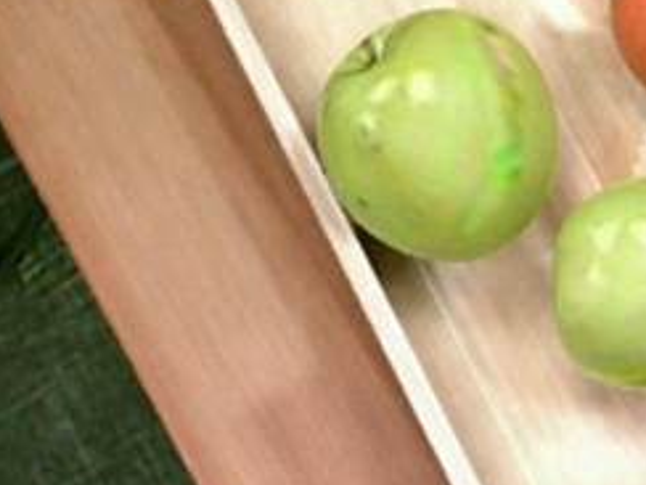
Question: What distance separates the green apple seen at [459, 136] from the camera in centimeters?
Answer: Roughly 62.8 cm.

Question: How far away from the viewer does the surface at [271, 155] sit in centimeters?
Answer: Depth: 71.9 cm.

Question: Give me the range from the camera to the surface at [377, 375]. [centimeters]
Answer: Estimated at 69.4 cm.

